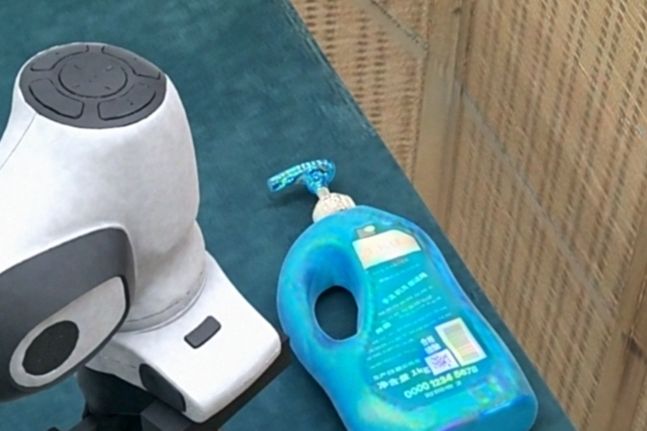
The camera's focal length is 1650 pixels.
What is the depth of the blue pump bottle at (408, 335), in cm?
122.0
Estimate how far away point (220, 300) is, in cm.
87.6
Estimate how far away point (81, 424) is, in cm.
94.2
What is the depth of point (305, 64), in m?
1.441
